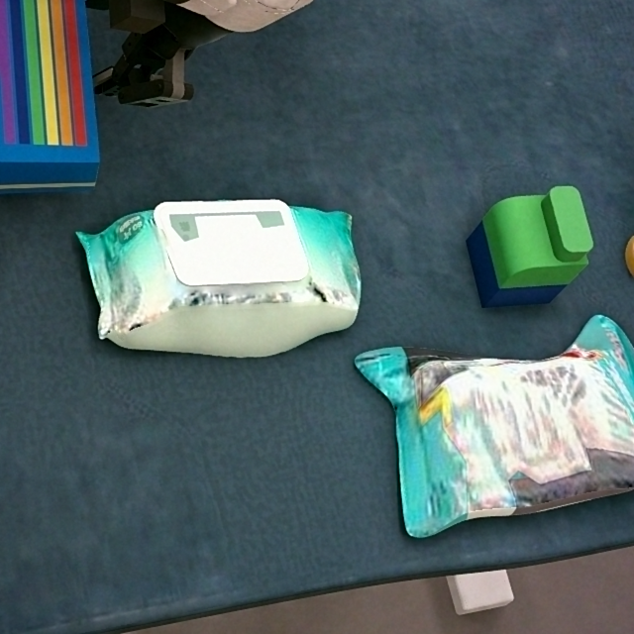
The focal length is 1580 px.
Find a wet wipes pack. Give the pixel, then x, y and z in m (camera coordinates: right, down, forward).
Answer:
(258, 288), at (-0.043, -0.021, 1.159)

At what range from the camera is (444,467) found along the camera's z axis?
1163 mm

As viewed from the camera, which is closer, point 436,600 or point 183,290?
point 183,290

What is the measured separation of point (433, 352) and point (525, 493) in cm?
13.4

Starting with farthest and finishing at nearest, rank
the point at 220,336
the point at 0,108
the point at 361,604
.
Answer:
the point at 361,604 > the point at 220,336 > the point at 0,108

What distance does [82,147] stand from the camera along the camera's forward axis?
109.5cm

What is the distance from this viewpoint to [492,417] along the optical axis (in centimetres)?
116.9

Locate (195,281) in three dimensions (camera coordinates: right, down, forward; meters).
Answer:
(-0.088, -0.025, 1.140)

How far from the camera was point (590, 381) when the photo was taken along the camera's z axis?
1.208 m

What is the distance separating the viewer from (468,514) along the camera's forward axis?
45.40 inches

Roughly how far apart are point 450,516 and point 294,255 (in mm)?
223

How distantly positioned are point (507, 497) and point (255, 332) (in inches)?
8.76

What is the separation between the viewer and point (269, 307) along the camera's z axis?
3.814 ft

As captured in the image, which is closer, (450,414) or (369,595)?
(450,414)

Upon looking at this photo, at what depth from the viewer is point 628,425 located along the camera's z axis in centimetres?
121.1

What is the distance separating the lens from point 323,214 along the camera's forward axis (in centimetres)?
121.6

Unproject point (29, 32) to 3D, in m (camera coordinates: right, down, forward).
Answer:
(-0.204, -0.202, 1.121)

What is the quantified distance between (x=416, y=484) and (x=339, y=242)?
7.70 inches
